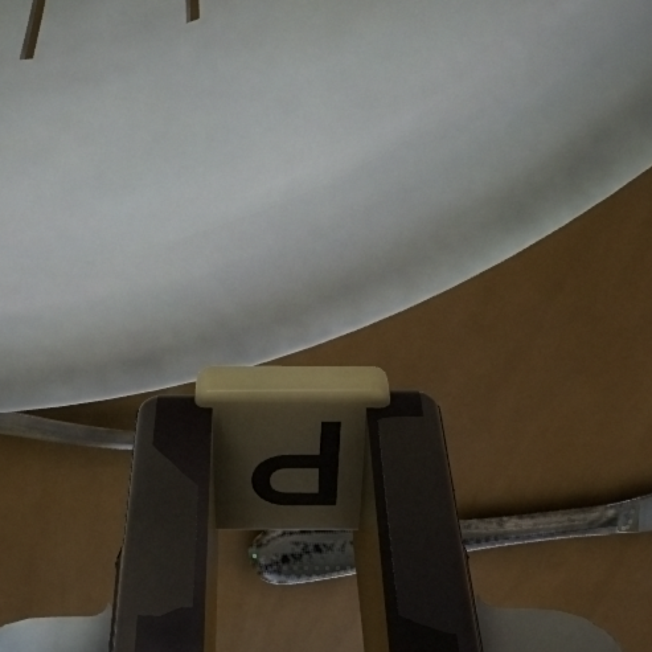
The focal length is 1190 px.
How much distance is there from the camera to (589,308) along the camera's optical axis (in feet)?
1.136

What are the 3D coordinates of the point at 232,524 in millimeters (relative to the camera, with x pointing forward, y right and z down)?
(123, -10, 21)

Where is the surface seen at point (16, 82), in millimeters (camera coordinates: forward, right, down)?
(188, -49, -38)

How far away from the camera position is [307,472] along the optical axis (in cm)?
11.9

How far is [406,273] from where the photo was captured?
14.5cm

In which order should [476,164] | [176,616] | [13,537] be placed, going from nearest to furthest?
[176,616]
[476,164]
[13,537]

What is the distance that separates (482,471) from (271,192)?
0.243 m

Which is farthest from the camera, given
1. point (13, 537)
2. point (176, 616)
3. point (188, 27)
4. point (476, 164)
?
point (13, 537)

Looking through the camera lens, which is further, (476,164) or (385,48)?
(385,48)

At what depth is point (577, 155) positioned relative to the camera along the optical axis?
13.8 centimetres

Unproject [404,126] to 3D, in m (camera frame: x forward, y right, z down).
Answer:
(0.147, 0.009, -0.024)

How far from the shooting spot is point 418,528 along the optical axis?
10.1 centimetres

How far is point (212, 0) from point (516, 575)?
26.6 centimetres

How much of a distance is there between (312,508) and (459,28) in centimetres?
6.7

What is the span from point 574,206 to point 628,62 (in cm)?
1.7

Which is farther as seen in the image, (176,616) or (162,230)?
(162,230)

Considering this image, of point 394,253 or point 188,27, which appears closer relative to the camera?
point 394,253

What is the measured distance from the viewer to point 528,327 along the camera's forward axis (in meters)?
0.349

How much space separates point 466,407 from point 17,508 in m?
0.146

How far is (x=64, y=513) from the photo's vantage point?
37.9 centimetres

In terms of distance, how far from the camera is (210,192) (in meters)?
0.155

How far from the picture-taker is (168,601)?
0.309 ft
